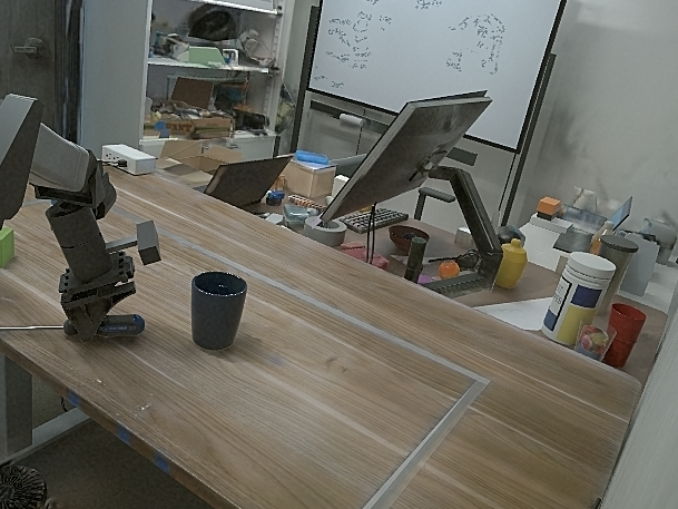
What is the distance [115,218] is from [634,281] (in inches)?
60.70

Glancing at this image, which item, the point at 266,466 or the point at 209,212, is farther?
the point at 209,212

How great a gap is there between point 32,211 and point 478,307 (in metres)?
1.070

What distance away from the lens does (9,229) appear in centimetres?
110.7

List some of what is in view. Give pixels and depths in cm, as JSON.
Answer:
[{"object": "dark blue cup", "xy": [225, 293], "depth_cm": 99.9}, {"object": "screwdriver", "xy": [137, 323], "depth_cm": 94.8}, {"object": "clear cup", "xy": [596, 342], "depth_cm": 134.9}, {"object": "laptop", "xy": [244, 182], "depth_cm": 181.8}, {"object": "wipes canister", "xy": [559, 326], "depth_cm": 146.0}, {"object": "red cup", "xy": [627, 330], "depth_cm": 136.7}]

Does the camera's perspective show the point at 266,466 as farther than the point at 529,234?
No

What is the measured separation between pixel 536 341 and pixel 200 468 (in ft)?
2.371

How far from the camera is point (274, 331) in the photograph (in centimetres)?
105.5

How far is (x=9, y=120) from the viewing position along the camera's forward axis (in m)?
0.576

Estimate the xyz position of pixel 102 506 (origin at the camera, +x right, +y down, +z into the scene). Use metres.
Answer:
(-0.669, 0.714, 1.759)

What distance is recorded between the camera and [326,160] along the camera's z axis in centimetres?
219.5

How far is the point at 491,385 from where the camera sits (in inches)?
40.00

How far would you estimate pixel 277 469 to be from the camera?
0.754 meters

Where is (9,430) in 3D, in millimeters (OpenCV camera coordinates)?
(-931, 497, 1759)

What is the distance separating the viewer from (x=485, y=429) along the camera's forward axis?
0.903 metres

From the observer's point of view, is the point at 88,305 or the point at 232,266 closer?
the point at 88,305

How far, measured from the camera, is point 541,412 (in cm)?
96.9

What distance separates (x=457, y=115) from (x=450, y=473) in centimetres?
108.0
